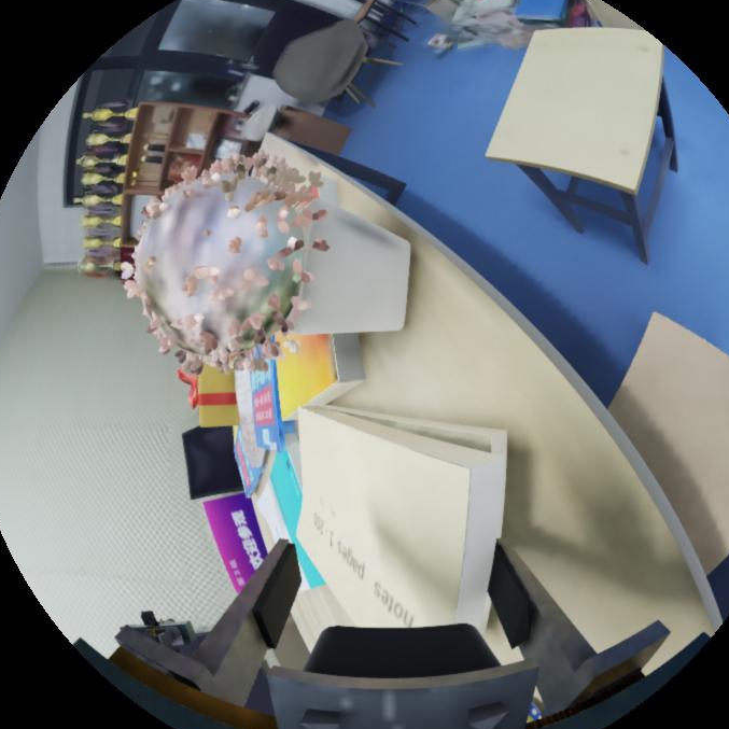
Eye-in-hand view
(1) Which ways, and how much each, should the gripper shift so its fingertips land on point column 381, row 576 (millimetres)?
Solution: Left by 5 mm, down by 31 mm, forward by 28 mm.
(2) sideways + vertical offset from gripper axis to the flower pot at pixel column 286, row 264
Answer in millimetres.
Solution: Left by 45 mm, up by 126 mm.
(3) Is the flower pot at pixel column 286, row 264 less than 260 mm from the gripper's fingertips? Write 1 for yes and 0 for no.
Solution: 1
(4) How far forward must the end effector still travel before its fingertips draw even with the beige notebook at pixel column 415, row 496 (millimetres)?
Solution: 8 mm.
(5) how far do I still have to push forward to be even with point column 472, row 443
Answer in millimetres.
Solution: 28 mm.
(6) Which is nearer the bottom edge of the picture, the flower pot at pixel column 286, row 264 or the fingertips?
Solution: The fingertips.
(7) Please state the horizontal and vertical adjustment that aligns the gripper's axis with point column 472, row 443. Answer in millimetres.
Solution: Right by 37 mm, up by 47 mm.
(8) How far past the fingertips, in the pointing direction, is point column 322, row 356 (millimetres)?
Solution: 132 mm.
